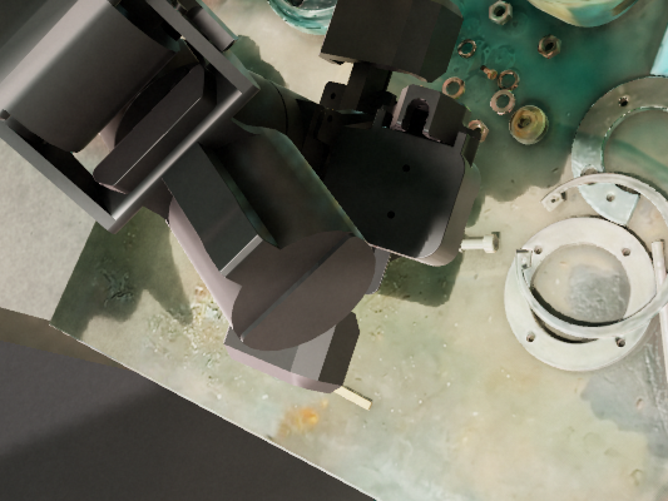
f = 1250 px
Query: Estimate the camera's range to the small bushing seen at column 538, row 117. I need it in mm. Leave out the unit.
Result: 678
Query: Find the distance between the small bushing seen at column 538, row 117 and the silver bolt seen at column 490, row 242. I need it in mm. Leave out the unit.
Result: 74
Query: Compute the depth difference, the silver bolt seen at column 490, row 242 minus the spot at column 19, row 120. I need it in mm. Leave out the unit.
Result: 248
